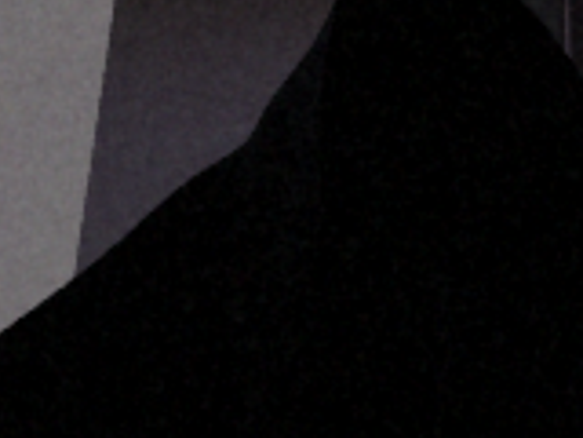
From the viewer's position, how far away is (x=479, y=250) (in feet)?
1.009

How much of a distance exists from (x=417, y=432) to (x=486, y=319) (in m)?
0.023

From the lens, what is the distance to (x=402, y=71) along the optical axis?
0.280m

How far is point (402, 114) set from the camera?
0.285 m

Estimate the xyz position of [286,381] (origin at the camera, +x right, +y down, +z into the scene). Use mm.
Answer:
(-1, 16, 192)

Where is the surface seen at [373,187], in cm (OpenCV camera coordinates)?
(1.2, -0.5, 28.6)

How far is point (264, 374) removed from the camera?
201 millimetres

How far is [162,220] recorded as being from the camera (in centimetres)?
24.8

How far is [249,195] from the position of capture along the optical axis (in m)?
0.226

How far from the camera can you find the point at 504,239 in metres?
0.312

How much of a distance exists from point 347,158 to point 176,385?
6.6cm

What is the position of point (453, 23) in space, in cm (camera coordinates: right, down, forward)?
(2.3, -2.8, 28.0)

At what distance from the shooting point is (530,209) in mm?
314

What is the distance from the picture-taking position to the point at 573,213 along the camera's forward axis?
0.320 m
